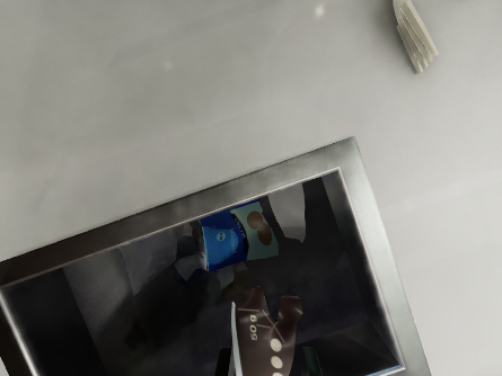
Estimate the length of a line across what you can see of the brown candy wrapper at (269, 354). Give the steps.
Physical span: about 3.2 cm
Endpoints: (233, 354), (294, 354)
Apparent span = 294 - 233 = 61 px
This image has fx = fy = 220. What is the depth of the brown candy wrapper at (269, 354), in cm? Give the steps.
Depth = focal length * physical span / apparent span = 220 * 3.2 / 61 = 11.5 cm
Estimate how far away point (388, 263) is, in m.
0.15
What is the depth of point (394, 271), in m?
0.15
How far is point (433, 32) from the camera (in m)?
0.14
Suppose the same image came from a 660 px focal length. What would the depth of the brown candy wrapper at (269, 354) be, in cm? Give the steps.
Depth = focal length * physical span / apparent span = 660 * 3.2 / 61 = 34.6 cm
